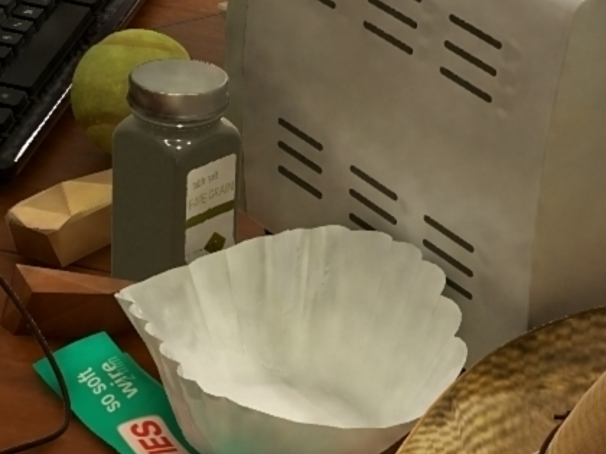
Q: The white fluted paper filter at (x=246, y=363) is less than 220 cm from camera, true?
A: Yes
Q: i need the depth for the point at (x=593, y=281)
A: 118.3 cm
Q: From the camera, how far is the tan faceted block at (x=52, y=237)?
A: 132.7 cm
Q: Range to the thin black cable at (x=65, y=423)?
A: 121.2 cm
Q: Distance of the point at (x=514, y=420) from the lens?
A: 114.2 cm
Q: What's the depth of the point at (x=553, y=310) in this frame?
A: 117.7 cm
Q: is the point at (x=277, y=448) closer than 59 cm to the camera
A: No
